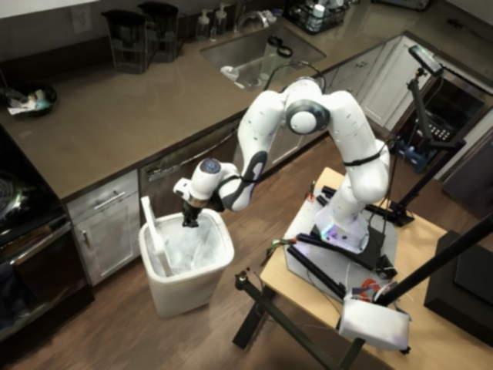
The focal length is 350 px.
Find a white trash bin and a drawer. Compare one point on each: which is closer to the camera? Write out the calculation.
White trash bin: pixel (183, 251), depth ≈ 174.5 cm
Drawer: pixel (122, 187), depth ≈ 141.4 cm
Comparison: 141.4 < 174.5
Answer: drawer
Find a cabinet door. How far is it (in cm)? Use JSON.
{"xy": [113, 229], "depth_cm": 159.1}
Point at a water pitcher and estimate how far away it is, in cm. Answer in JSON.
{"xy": [167, 25], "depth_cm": 161.7}
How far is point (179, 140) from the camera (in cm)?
146.4
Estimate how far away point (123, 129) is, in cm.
143.6
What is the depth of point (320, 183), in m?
1.606
